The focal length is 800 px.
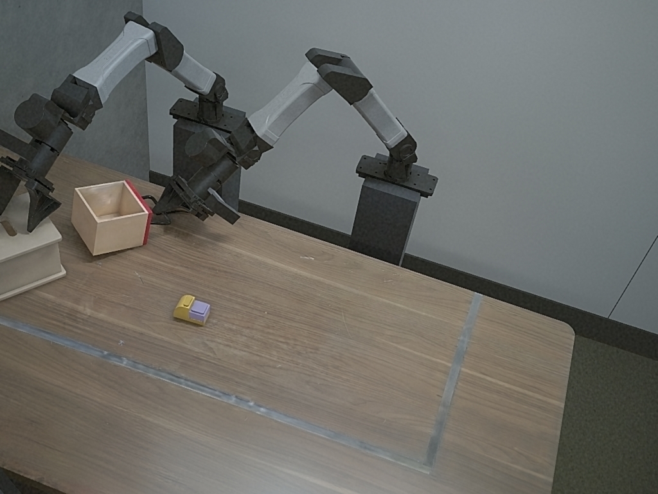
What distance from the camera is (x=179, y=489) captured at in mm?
1326

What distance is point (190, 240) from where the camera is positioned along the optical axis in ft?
5.686

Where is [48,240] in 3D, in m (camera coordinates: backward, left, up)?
(-1.523, 0.534, 0.012)

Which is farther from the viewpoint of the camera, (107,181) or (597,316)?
(597,316)

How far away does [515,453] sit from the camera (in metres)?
1.467

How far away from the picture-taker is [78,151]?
2466 mm

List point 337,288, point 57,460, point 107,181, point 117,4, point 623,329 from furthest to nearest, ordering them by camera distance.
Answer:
1. point 623,329
2. point 117,4
3. point 107,181
4. point 337,288
5. point 57,460

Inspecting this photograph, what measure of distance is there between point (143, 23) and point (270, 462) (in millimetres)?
919

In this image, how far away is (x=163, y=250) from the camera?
1.701 metres

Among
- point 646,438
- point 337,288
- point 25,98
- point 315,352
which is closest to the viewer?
point 315,352

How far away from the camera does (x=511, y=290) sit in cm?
286.4

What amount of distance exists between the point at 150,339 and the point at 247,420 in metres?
0.256

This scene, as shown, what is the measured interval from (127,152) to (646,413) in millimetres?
1993

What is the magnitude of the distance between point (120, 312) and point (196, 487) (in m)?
0.406

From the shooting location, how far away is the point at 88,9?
2.266 metres

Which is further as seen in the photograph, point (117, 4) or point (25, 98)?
point (117, 4)

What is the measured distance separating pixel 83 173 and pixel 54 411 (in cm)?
63.6

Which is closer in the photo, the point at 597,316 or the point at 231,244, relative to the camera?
the point at 231,244

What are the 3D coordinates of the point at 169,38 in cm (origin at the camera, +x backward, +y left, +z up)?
(-164.2, 32.7, 42.8)

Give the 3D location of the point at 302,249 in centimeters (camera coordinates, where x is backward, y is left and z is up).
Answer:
(-176.2, 5.9, -0.5)

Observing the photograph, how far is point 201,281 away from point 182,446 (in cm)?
38.5

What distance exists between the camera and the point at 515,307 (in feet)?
5.671

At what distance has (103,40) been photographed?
2401 mm
